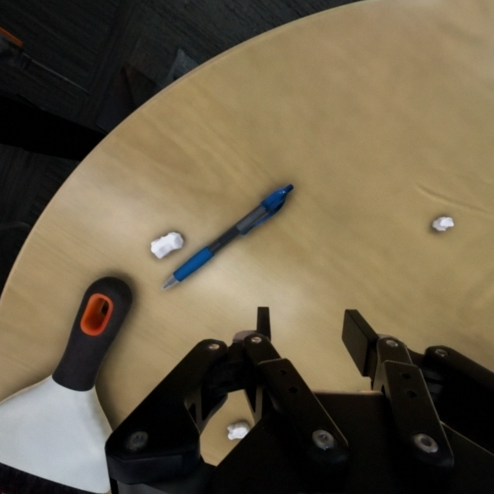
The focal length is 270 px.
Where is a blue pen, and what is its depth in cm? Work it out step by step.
Position in the image: (253, 217)
Endpoints: (164, 290), (293, 187)
Span in the image = sqrt((293 - 164)^2 + (290 - 187)^2) = 165 px
Physical span ≈ 14.2 cm
Distance from the camera = focal length * physical span / span in the image = 270 * 14.2 / 165 = 23.2 cm
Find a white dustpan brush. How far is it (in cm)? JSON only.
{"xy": [68, 433], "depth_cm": 24.9}
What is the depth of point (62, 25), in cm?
79.5
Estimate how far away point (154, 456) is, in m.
0.067
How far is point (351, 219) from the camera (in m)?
0.231
